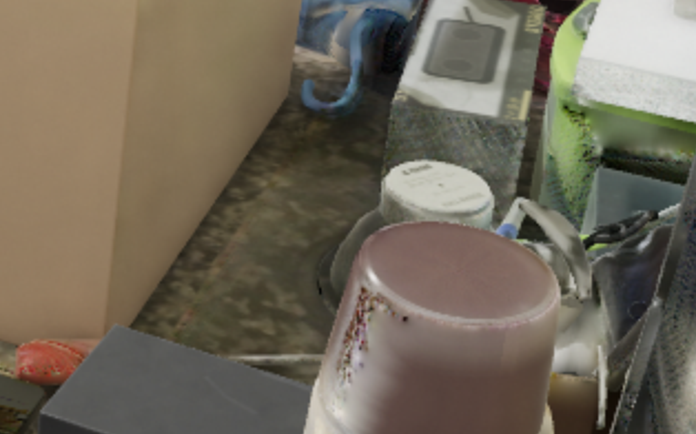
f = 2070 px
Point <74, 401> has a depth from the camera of 1.11 metres.
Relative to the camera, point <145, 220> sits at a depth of 1.26 metres.
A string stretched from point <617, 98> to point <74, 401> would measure 0.47 metres.
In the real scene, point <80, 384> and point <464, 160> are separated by 0.39 metres, point to point.
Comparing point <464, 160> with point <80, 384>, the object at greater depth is point <464, 160>.
